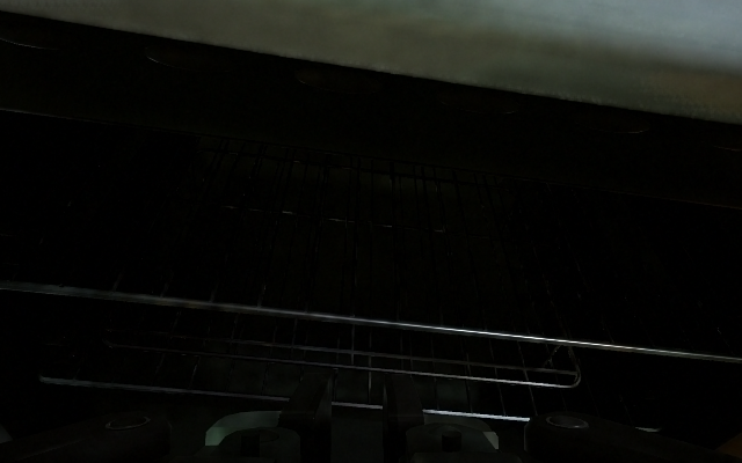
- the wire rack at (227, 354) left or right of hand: left
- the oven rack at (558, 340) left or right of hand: right
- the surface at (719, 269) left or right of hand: right
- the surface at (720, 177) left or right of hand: right
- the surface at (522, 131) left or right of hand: right
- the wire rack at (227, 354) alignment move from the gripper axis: 90 mm to the left; 22 mm down
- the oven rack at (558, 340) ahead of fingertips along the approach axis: 173 mm
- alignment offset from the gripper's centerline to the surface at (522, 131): 60 mm to the right; 87 mm up
